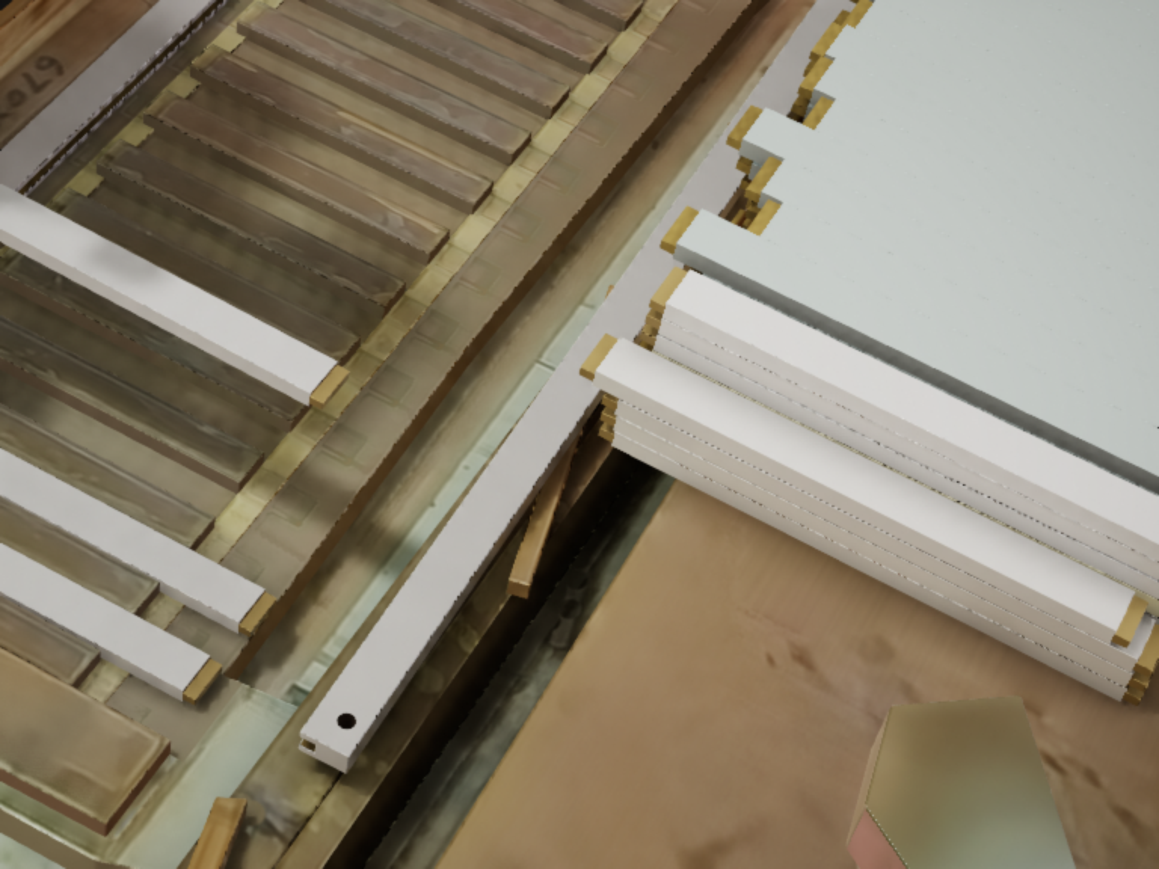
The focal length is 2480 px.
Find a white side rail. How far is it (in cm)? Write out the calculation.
Pixel: (141, 58)
Edges: (89, 66), (123, 102)
Span in pixels = sqrt((123 - 89)^2 + (102 - 66)^2) = 50 px
Real span: about 2.6 cm
Distance from the camera = focal length * real span / span in pixels = 2480 * 2.6 / 50 = 129.0 cm
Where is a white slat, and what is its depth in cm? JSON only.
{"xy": [41, 228], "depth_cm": 110.0}
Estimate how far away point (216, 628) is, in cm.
114.0
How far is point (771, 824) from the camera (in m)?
0.914
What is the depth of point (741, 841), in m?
0.908
